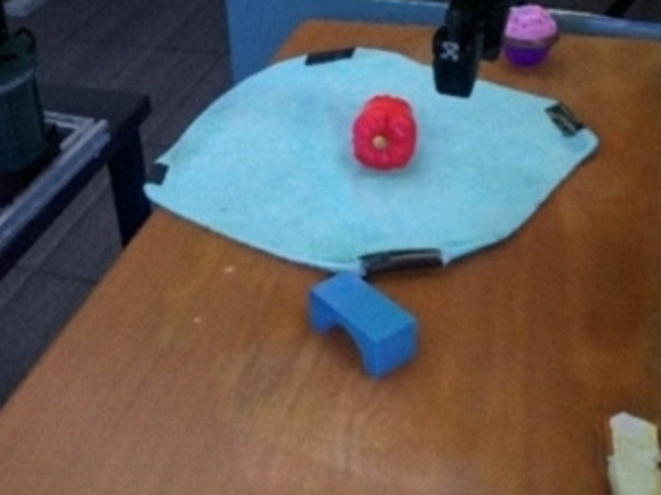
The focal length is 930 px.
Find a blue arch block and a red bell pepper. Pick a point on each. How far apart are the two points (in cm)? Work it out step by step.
Blue arch block: pixel (360, 318), depth ≈ 52.1 cm
Red bell pepper: pixel (371, 131), depth ≈ 67.2 cm
Gap across the image ≈ 12.3 cm
Depth gap = 67.2 - 52.1 = 15.1 cm
Straight-line distance = √(gap across the image² + depth gap²) = √(12.3² + 15.1²) = 19.5 cm
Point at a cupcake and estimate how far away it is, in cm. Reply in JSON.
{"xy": [522, 29], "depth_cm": 79.1}
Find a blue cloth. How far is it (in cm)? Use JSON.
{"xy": [284, 118], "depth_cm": 77.4}
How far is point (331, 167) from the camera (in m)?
0.70
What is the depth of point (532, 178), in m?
0.67
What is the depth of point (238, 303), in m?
0.59
